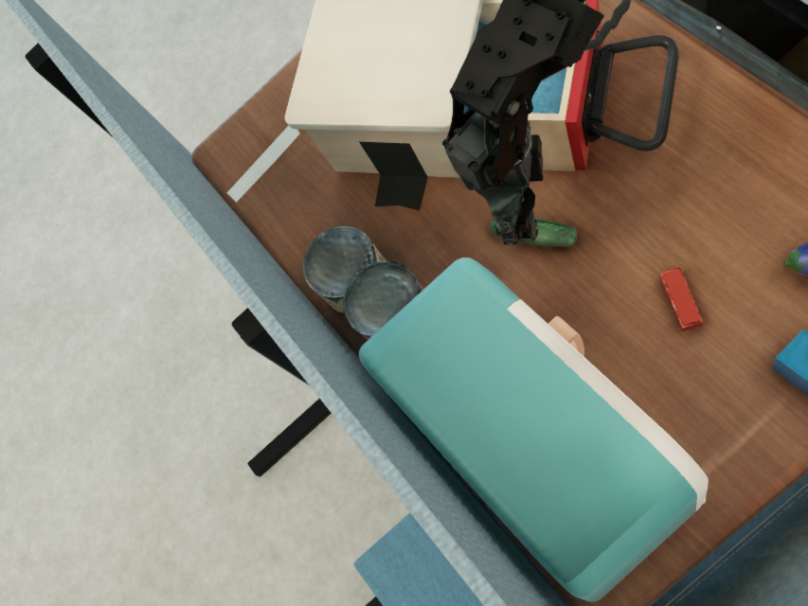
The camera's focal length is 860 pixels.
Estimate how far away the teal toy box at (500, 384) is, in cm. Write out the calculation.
True size: about 21.7 cm
Endpoints: (418, 294), (652, 551)
Size in pixels = sqrt((652 - 418)^2 + (551 - 294)^2) = 348 px
Distance = focal length * true size / size in pixels = 860 * 21.7 / 348 = 53.6 cm
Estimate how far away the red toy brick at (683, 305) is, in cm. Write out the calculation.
True size: about 4.8 cm
Endpoints: (669, 270), (693, 328)
Size in pixels = sqrt((693 - 669)^2 + (328 - 270)^2) = 63 px
Distance = focal length * true size / size in pixels = 860 * 4.8 / 63 = 65.5 cm
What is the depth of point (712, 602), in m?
0.653
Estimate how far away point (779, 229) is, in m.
0.667
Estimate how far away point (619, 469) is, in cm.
50.7
